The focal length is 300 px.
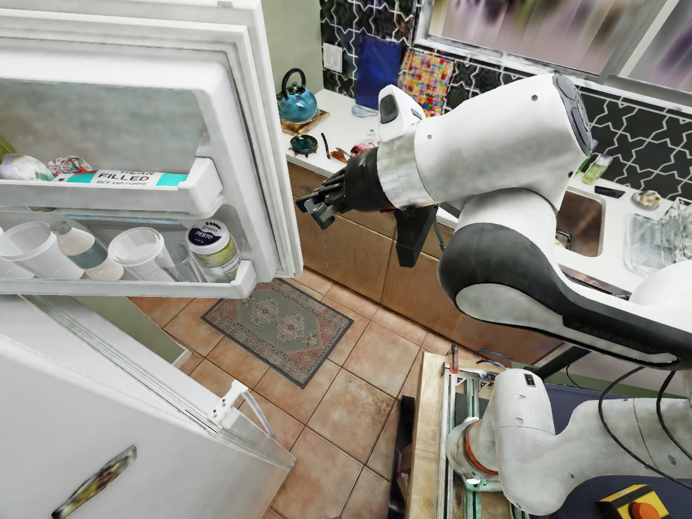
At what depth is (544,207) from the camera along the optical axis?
280 millimetres

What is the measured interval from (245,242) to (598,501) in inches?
38.04

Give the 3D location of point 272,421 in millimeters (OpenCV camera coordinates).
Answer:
(-371, 837, 1559)

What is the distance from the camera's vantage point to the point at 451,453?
0.814 metres

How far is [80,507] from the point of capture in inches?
13.84

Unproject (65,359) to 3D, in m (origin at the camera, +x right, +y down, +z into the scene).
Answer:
(-0.550, 0.199, 0.627)

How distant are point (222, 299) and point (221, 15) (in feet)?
6.004

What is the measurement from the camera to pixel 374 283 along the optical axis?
1.804 meters

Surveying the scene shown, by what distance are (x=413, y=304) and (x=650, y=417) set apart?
131.3 centimetres

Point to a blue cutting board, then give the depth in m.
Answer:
(385, 62), 1.561 m

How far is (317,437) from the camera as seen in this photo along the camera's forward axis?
1511 millimetres

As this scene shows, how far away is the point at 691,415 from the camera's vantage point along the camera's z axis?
0.380 metres

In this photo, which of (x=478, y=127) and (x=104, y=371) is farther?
(x=104, y=371)

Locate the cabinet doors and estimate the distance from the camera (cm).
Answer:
[364,250], 163.7 cm

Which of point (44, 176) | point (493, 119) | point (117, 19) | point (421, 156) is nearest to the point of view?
point (493, 119)

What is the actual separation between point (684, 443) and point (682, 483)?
7.6 centimetres

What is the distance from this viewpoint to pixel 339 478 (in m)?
1.400

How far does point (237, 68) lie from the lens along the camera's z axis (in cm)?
41.4

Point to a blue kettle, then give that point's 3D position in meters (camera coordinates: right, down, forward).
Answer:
[288, 111], at (-0.266, -0.693, 1.487)

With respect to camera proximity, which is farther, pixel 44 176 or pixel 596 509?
pixel 596 509
